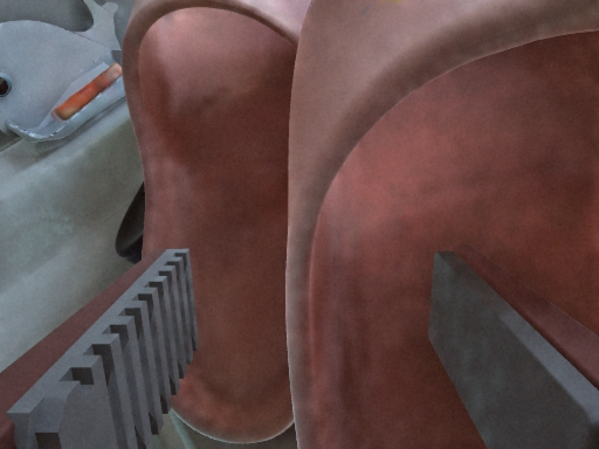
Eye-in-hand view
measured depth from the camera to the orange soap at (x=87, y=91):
13.3 inches
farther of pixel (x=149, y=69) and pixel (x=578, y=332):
pixel (x=149, y=69)
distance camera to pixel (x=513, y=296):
2.0 inches
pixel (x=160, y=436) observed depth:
8.0 inches
